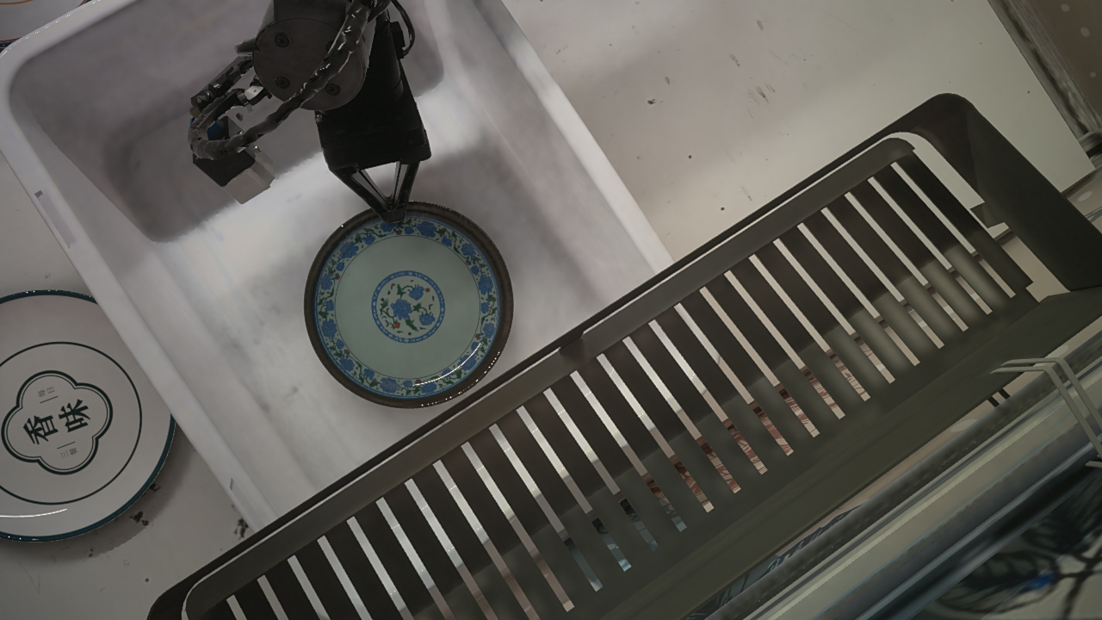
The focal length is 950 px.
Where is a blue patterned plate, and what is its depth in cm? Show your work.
Pixel: (446, 312)
Edge pixels: (305, 325), (512, 286)
Size in the image = sqrt((512 - 305)^2 + (325 - 286)^2) = 211 px
True size: about 15.2 cm
Distance from the camera = focal length * true size / size in the image = 950 * 15.2 / 211 = 68.4 cm
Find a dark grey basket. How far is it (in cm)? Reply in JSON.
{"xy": [721, 534], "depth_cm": 39.8}
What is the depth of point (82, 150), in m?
0.670
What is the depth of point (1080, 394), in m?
0.350
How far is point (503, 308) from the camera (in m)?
0.708
